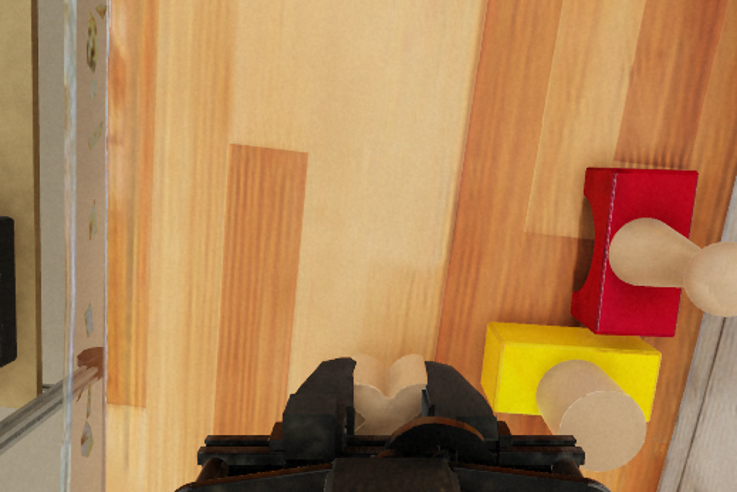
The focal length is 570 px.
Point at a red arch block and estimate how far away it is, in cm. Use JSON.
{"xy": [628, 305], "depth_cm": 20.6}
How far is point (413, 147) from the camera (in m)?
0.224
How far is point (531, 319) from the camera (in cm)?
23.8
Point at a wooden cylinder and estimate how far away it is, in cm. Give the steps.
Pixel: (619, 423)
Endpoints: (545, 372), (631, 459)
Apparent size = sqrt((631 - 545)^2 + (459 - 372)^2) = 122 px
True size: about 4.0 cm
Distance = focal length * true size / apparent size = 570 * 4.0 / 122 = 18.7 cm
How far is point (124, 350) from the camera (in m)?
0.243
